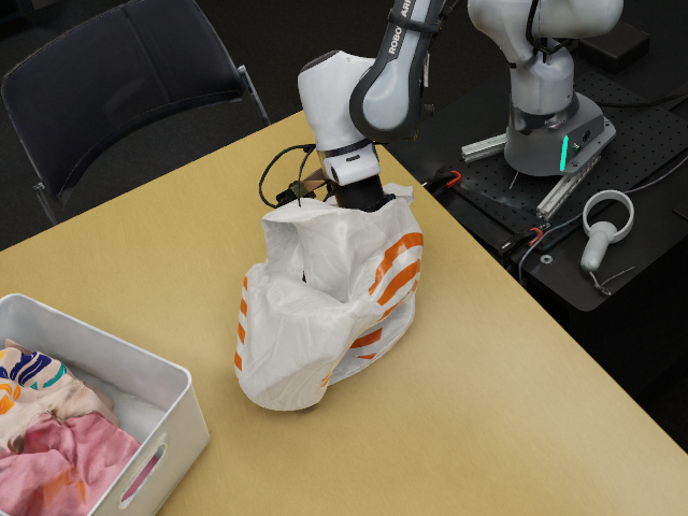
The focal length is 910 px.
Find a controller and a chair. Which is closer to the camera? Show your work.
Controller: at (588, 263), depth ~ 160.9 cm
Chair: at (173, 58), depth ~ 202.3 cm
Comparison: 160.9 < 202.3
Answer: controller
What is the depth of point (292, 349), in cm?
130.4
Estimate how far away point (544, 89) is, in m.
1.601
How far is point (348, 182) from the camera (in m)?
1.319
